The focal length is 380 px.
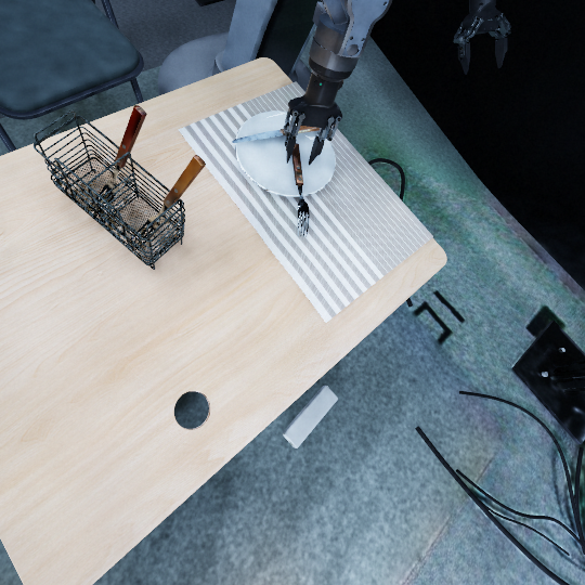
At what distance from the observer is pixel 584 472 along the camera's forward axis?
142.0cm

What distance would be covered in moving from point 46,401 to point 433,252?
0.69 meters

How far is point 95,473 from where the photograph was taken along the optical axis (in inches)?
19.72

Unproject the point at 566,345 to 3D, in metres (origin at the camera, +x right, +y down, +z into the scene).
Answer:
(1.029, 0.183, 1.548)

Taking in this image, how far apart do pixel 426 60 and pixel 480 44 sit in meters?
0.23

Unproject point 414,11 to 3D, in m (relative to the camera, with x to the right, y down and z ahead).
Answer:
(0.464, -1.081, 1.347)

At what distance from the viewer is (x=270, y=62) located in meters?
0.79

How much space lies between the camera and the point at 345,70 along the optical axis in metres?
0.52

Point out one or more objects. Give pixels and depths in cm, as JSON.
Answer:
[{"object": "folding chair", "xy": [54, 43], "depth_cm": 82.9}, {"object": "black wire cutlery basket", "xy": [90, 189], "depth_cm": 44.4}]

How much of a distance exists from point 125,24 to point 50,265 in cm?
146.5

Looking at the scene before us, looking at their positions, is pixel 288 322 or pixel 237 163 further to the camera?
pixel 237 163

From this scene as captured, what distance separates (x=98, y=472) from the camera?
0.50m

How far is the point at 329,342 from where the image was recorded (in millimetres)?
643

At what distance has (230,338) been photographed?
0.60 meters

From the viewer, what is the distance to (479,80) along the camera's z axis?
4.199 feet

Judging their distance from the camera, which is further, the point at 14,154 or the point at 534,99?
the point at 534,99

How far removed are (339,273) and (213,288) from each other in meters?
0.23

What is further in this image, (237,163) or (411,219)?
(411,219)
